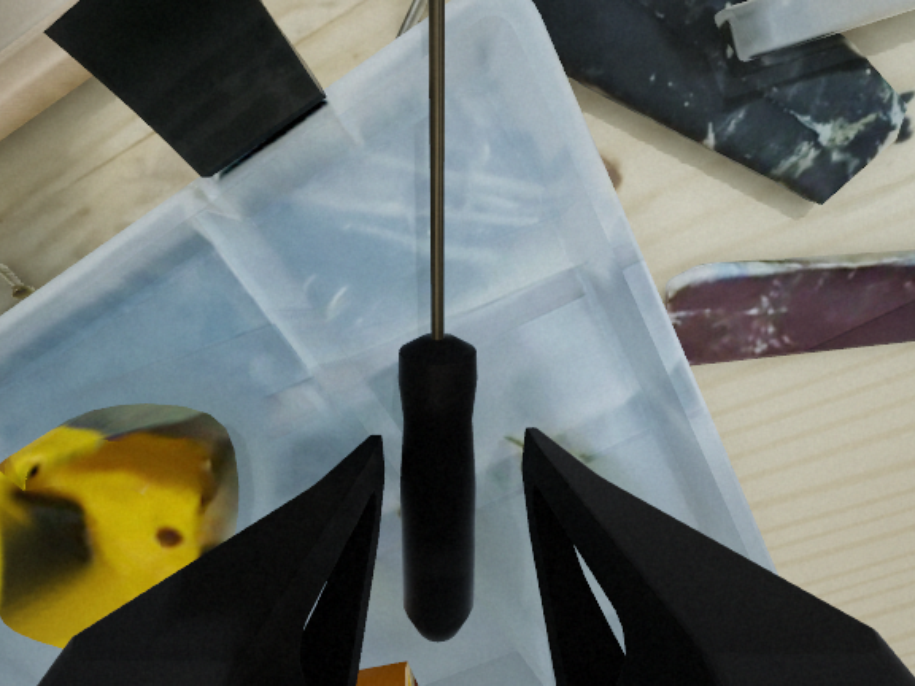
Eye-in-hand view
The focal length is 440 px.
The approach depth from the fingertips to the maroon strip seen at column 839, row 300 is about 5 cm.
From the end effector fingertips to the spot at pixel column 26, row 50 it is 15 cm.
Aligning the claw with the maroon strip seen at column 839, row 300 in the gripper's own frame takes 13 cm right and 2 cm up.
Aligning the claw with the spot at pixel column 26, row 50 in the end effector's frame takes 11 cm left and 10 cm up.
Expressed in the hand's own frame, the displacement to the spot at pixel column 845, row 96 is 11 cm right, 8 cm up and 5 cm forward.
